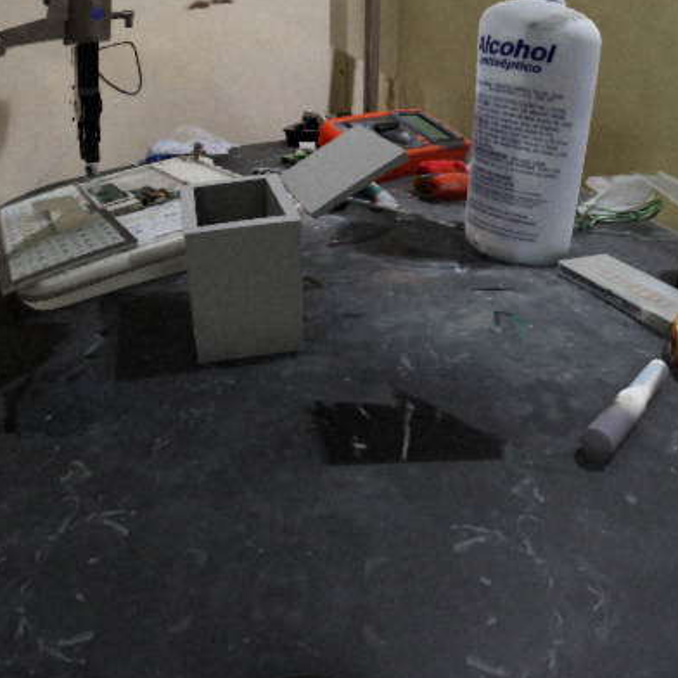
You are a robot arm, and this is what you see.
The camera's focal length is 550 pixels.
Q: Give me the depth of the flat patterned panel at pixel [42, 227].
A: 0.403 m or so.
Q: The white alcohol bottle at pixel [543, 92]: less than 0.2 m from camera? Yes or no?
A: No
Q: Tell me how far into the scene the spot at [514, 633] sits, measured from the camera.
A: 0.146 m or so.
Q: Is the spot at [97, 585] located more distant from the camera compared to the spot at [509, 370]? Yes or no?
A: No
